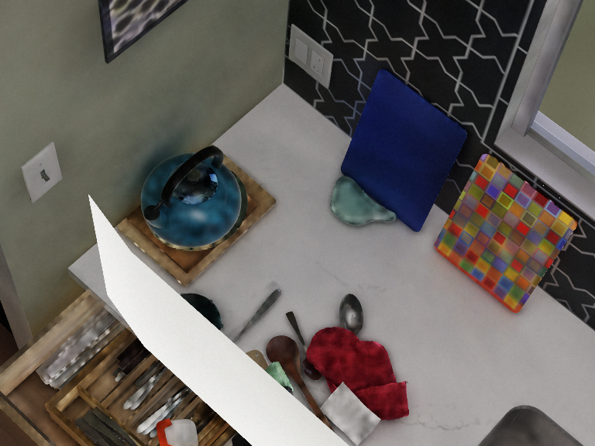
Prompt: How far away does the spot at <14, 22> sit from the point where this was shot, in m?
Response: ~1.82 metres

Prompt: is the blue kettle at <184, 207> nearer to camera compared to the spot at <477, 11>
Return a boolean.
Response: false

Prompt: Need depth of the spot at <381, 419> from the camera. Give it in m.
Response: ~2.38 metres

